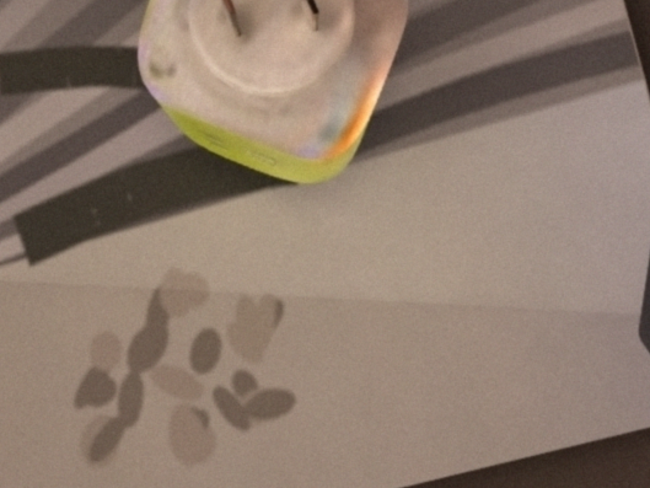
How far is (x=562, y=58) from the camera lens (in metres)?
0.280

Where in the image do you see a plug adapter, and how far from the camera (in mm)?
[221,35], 200 mm

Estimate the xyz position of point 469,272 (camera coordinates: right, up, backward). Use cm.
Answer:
(4.3, -0.8, -27.6)

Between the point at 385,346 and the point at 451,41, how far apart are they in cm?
9.4

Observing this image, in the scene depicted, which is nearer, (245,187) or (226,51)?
(226,51)

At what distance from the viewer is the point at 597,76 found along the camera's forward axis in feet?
0.917

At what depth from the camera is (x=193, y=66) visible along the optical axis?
0.667ft

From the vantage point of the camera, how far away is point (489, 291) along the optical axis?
27.6 centimetres

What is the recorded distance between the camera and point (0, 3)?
277 mm

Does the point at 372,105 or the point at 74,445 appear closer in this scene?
the point at 372,105

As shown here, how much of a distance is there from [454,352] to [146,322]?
9.0cm

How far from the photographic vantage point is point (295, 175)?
0.813 ft

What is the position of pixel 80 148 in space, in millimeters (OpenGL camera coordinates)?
(-73, 28, -275)

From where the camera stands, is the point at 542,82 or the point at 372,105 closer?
the point at 372,105

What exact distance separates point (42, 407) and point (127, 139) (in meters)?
0.081

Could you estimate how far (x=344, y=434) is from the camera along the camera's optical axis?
266 mm

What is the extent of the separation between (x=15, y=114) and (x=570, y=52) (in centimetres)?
16.7

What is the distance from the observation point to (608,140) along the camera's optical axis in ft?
0.915
